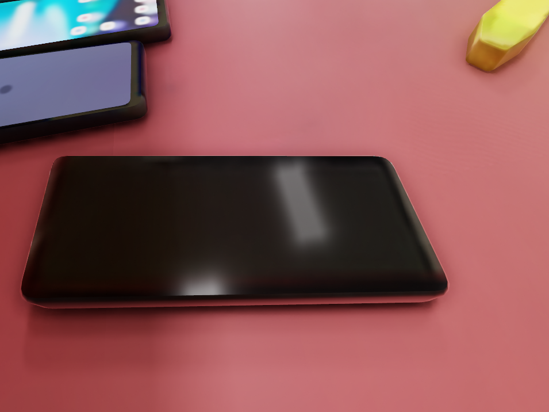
(1) Which is at a greater distance from the camera, the surface at [344, 309] or the lilac phone seen at [68, 92]?
Solution: the lilac phone seen at [68, 92]
(2) How far apart are the surface at [129, 369] and the black phone seen at [233, 234] in real space, point to point?
Solution: 0.064 metres
(3) The black phone seen at [233, 234] and the surface at [303, 28]: which one is nearer to the camera?
Solution: the black phone seen at [233, 234]
(4) Depth to the surface at [129, 369], please.
Solution: 0.104 metres
